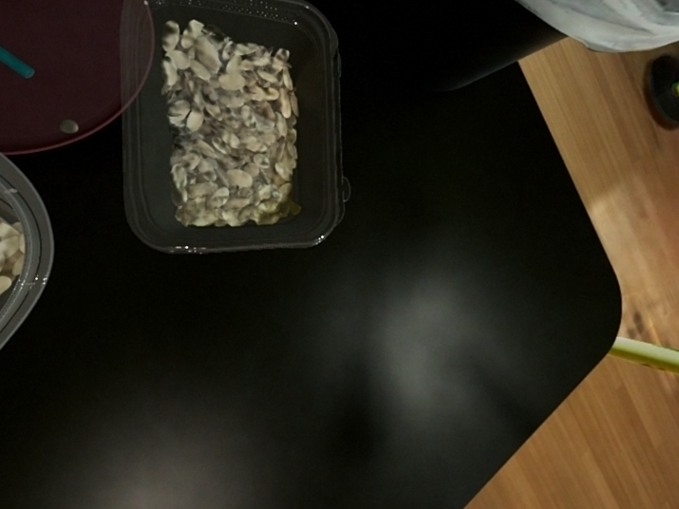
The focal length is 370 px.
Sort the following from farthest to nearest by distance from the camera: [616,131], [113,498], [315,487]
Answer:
[616,131]
[315,487]
[113,498]

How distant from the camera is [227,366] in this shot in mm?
329

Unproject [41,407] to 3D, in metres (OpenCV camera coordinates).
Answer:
(-0.200, 0.102, 0.299)

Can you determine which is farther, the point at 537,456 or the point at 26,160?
the point at 537,456

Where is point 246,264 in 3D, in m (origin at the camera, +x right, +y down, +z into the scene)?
(-0.075, 0.006, 0.330)

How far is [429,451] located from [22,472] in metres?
0.315

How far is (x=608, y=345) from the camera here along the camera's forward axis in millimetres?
443

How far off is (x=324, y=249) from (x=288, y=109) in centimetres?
12.6

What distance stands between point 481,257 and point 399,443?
0.201 meters

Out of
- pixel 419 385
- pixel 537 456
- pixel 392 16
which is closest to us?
pixel 392 16

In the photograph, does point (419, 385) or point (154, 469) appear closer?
point (154, 469)

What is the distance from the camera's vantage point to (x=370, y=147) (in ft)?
1.171

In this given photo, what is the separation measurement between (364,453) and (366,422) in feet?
0.090

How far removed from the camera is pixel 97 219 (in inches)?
11.93

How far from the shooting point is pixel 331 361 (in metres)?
0.351

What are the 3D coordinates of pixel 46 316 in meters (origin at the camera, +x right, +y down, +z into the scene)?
(-0.201, 0.041, 0.298)

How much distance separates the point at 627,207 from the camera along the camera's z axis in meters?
1.428

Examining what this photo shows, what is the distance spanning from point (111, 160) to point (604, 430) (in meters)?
1.793

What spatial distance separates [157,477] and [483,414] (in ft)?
0.975

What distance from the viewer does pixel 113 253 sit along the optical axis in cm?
30.6

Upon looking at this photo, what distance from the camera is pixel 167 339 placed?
1.041 ft

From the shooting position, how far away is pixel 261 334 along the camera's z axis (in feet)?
1.099

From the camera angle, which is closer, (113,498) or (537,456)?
(113,498)
